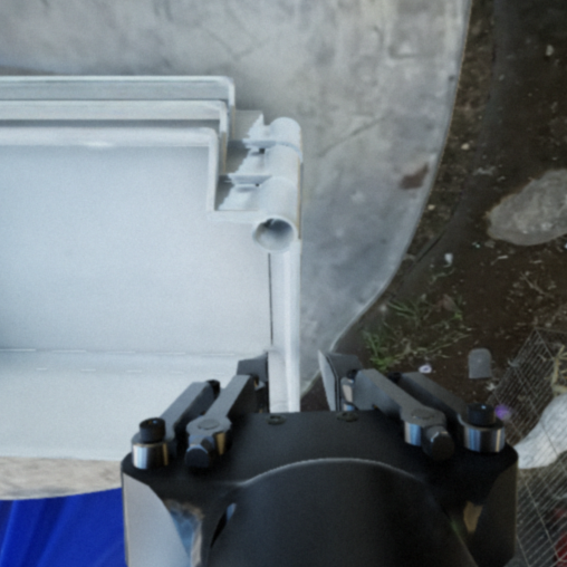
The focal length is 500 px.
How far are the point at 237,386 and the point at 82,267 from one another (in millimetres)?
187

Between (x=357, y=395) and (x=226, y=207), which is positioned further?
(x=226, y=207)

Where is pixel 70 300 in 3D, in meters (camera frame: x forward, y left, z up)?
(0.315, 0.133, -0.011)

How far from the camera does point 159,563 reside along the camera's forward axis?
11.1 cm

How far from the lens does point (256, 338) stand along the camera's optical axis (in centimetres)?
33.1

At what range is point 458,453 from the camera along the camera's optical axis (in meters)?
0.120

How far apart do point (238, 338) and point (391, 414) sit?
0.204m

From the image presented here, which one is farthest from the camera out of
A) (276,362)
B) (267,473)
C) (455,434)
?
(276,362)

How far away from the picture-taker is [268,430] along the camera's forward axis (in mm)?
134

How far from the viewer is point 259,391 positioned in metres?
0.165

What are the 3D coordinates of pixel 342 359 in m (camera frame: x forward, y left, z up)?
(0.196, -0.022, -0.029)

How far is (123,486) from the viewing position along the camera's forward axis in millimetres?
116

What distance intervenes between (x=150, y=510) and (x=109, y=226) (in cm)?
19.7

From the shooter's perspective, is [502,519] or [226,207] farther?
[226,207]

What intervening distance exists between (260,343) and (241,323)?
21 mm

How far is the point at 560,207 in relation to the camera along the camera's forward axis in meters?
1.008

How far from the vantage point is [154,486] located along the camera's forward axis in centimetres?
11.0
